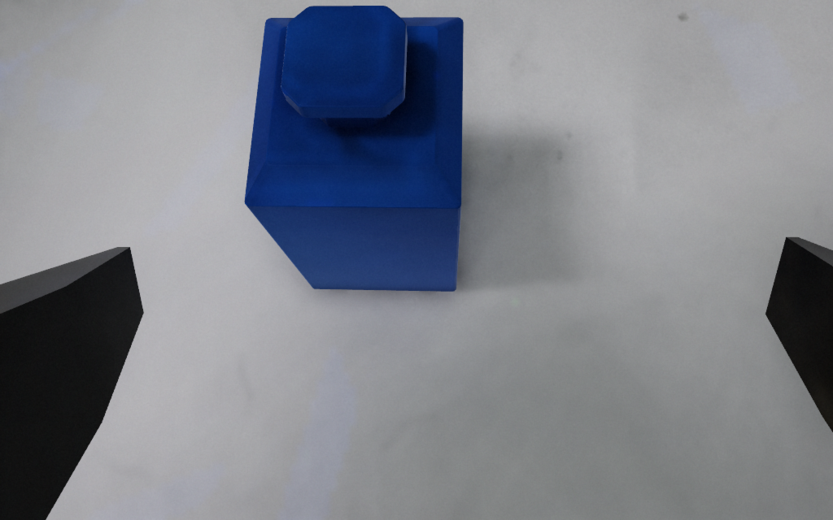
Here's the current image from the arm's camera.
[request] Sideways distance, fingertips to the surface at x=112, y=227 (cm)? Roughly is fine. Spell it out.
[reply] Left: ten centimetres.
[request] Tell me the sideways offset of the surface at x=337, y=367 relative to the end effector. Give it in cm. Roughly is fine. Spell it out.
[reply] Left: three centimetres.
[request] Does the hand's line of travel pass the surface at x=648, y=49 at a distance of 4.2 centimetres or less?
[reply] Nope.
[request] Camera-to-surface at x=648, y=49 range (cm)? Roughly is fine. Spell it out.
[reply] Twenty-two centimetres.
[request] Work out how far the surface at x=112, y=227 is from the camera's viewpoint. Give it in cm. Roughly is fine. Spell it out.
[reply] Twenty-one centimetres.
